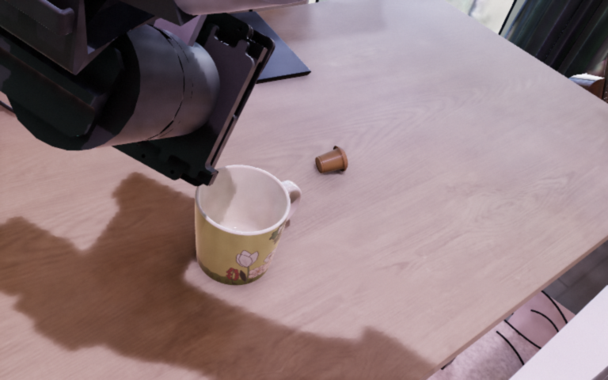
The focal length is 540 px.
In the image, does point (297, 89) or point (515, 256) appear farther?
point (297, 89)

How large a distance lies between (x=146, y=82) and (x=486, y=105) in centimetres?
68.7

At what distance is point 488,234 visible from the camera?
602 millimetres

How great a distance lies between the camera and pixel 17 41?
198 millimetres

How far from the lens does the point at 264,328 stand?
0.462 metres

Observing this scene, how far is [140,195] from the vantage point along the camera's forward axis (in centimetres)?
54.3

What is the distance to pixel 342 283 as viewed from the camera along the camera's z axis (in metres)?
0.513

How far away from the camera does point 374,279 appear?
524mm

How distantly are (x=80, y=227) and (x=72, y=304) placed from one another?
0.276 feet

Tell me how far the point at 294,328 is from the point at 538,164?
0.436 m

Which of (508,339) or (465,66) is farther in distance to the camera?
(508,339)

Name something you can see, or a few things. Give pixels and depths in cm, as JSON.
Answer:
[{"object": "floral coffee cup", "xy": [256, 200], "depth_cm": 50.7}, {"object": "brown coffee capsule", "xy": [326, 160], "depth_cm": 60.7}]

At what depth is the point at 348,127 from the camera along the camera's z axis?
2.286 feet

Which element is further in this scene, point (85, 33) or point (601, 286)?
point (601, 286)

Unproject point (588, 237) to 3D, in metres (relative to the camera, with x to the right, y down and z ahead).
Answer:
(0.333, 0.056, 0.631)

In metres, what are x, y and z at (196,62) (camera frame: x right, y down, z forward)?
(-0.054, -0.064, 0.270)

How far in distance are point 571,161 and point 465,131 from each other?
151mm

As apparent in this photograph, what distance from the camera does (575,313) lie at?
153.3cm
